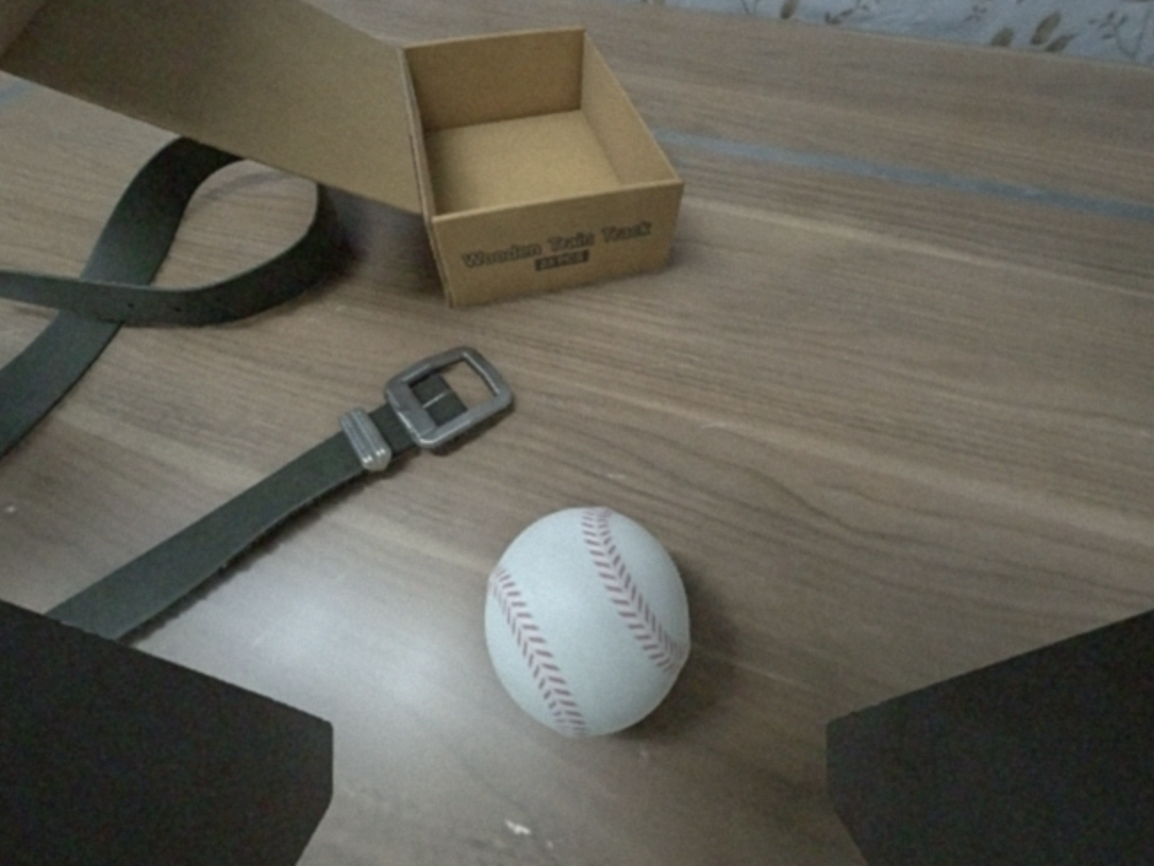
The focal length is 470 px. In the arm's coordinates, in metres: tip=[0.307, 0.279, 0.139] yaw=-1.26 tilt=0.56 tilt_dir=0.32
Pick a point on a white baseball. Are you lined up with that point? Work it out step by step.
White baseball: pixel (602, 634)
Spot straight below the gripper: (575, 720)
Gap right in the picture ≈ 0.008 m
Gap up in the picture ≈ 0.021 m
Picture right, in the arm's axes = (cos(yaw), sin(yaw)) = (cos(-1.26), sin(-1.26)) = (0.306, -0.952)
Picture up, in the arm's axes = (-sin(yaw), cos(yaw)) = (0.952, 0.306)
Move = gap right × picture right + gap up × picture up = 0.008 × (0.306, -0.952) + 0.021 × (0.952, 0.306) = (0.022, -0.001) m
Target = tip + move = (0.307, 0.279) + (0.022, -0.001) = (0.329, 0.278) m
Length of the move = √(0.022² + (-0.001)²) = 0.022 m
Lined up (within 0.02 m)? 0.022 ≥ 0.02, so no
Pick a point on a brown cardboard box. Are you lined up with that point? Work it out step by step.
Brown cardboard box: pixel (199, 32)
Spot straight below the gripper: (575, 720)
Gap right in the picture ≈ -0.177 m
Gap up in the picture ≈ 0.267 m
Picture right, in the arm's axes = (cos(yaw), sin(yaw)) = (cos(-1.26), sin(-1.26)) = (0.306, -0.952)
Picture up, in the arm's axes = (-sin(yaw), cos(yaw)) = (0.952, 0.306)
Move = gap right × picture right + gap up × picture up = -0.177 × (0.306, -0.952) + 0.267 × (0.952, 0.306) = (0.200, 0.250) m
Target = tip + move = (0.307, 0.279) + (0.200, 0.250) = (0.507, 0.529) m
Length of the move = √(0.200² + 0.250²) = 0.320 m
Lined up (within 0.02 m)? 0.320 ≥ 0.02, so no
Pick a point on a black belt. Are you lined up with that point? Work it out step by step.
Black belt: pixel (124, 259)
Spot straight below the gripper: (575, 720)
Gap right in the picture ≈ -0.286 m
Gap up in the picture ≈ 0.235 m
Picture right, in the arm's axes = (cos(yaw), sin(yaw)) = (cos(-1.26), sin(-1.26)) = (0.306, -0.952)
Picture up, in the arm's axes = (-sin(yaw), cos(yaw)) = (0.952, 0.306)
Move = gap right × picture right + gap up × picture up = -0.286 × (0.306, -0.952) + 0.235 × (0.952, 0.306) = (0.136, 0.344) m
Target = tip + move = (0.307, 0.279) + (0.136, 0.344) = (0.443, 0.623) m
Length of the move = √(0.136² + 0.344²) = 0.370 m
Lined up (within 0.02 m)? 0.370 ≥ 0.02, so no
